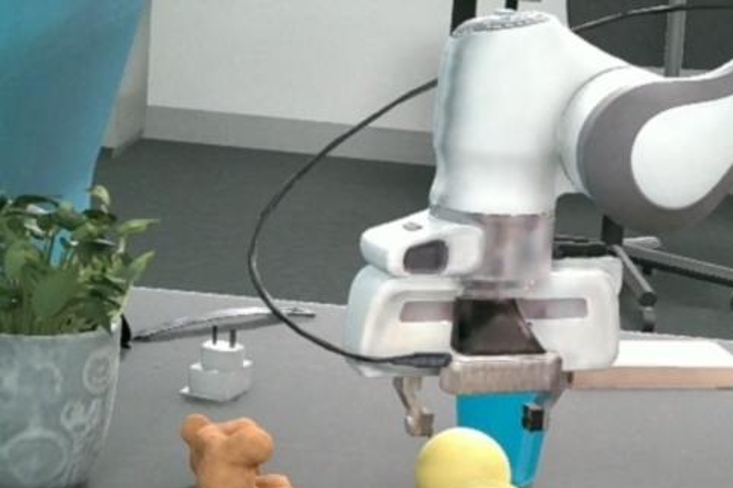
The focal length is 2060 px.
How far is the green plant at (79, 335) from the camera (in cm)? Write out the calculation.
Actual span ≈ 19.8 cm
Opposite edges: (79, 213), (79, 483)
Span in pixels = 483 - 213 = 270 px
Depth = focal length · actual span / span in pixels = 2060 · 19.8 / 270 = 151.1 cm
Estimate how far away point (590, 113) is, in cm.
135.3
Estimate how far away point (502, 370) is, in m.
1.423
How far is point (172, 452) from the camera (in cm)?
159.0
